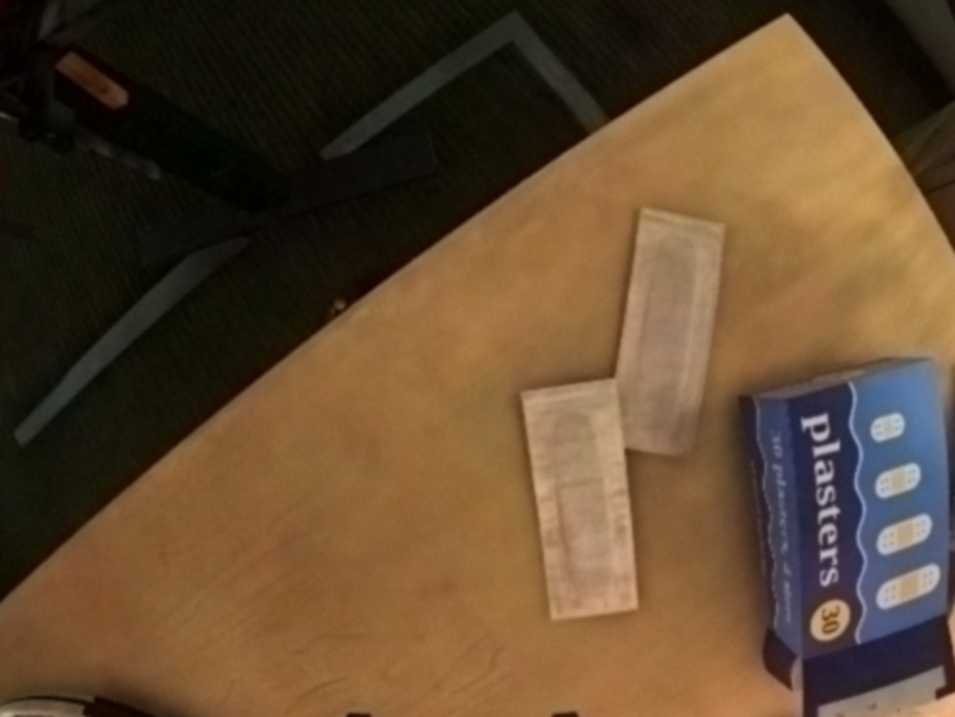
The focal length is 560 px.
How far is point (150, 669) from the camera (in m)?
0.230
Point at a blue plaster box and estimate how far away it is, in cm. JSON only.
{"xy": [852, 596], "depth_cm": 15.7}
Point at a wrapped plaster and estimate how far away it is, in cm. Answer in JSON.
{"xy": [650, 331], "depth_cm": 20.4}
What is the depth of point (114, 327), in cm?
106.3
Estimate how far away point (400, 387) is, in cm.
21.7
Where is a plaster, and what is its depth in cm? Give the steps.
Location: (569, 464)
Edges: (538, 505), (628, 493)
Apparent size = sqrt((628 - 538)^2 + (505 - 493)^2) = 91 px
Actual size ≈ 3.5 cm
Distance = focal length * actual size / apparent size = 560 * 3.5 / 91 = 21.5 cm
